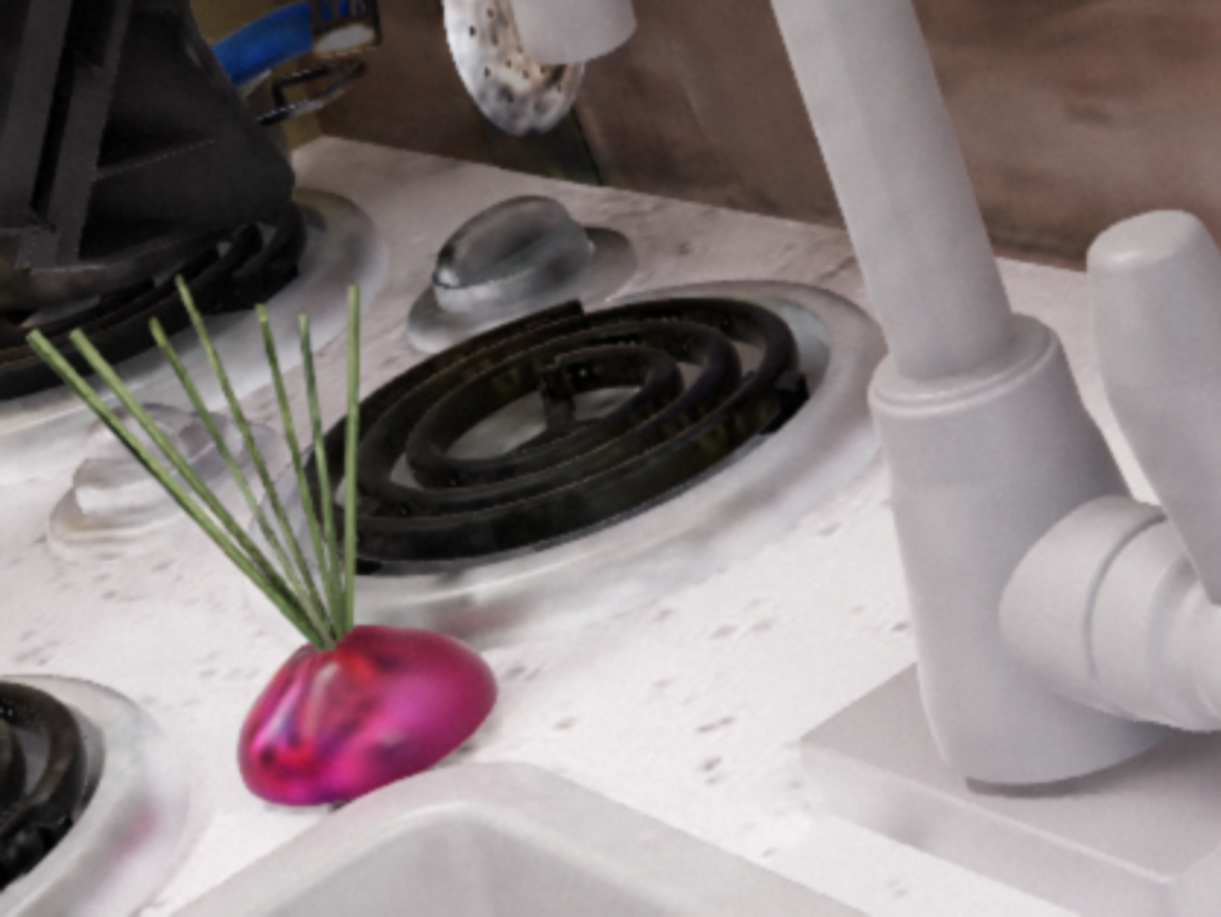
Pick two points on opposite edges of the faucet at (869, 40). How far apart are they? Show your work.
Actual size ≈ 1.8 cm
Edge pixels: (794, 69), (916, 23)
Size in the image = √((916 − 794)² + (69 − 23)²) = 130 px
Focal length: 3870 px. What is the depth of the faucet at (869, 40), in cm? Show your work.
Depth = focal length × actual size / size in the image = 3870 × 1.8 / 130 = 53.6 cm
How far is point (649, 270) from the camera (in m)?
0.861
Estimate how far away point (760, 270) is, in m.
0.838
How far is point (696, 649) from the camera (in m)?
0.677
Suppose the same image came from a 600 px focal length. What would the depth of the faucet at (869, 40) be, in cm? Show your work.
Depth = focal length × actual size / size in the image = 600 × 1.8 / 130 = 8.3 cm
